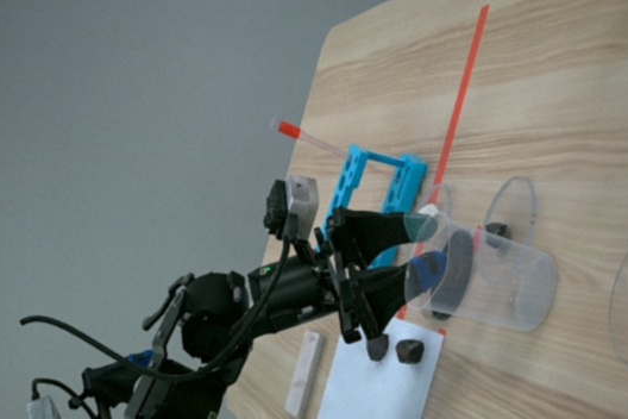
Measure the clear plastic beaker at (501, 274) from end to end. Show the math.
True size ≈ 11.4 cm
Endpoints: (409, 257), (555, 284)
Size in the image = √((555 - 409)² + (284 - 257)²) = 148 px
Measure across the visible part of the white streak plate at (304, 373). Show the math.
True size ≈ 10.1 cm
Endpoints: (293, 415), (315, 332)
Size in the image = √((315 - 293)² + (415 - 332)²) = 86 px
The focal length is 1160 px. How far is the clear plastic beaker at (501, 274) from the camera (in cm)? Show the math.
Depth = focal length × true size / size in the image = 1160 × 11.4 / 148 = 89.4 cm
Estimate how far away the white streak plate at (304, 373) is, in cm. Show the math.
Depth = focal length × true size / size in the image = 1160 × 10.1 / 86 = 136.2 cm
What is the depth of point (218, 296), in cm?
96.2
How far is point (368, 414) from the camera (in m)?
1.16
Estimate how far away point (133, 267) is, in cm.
269.3
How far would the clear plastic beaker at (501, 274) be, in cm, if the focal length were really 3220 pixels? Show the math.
Depth = focal length × true size / size in the image = 3220 × 11.4 / 148 = 248.0 cm
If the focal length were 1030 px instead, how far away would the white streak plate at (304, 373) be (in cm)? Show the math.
Depth = focal length × true size / size in the image = 1030 × 10.1 / 86 = 121.0 cm
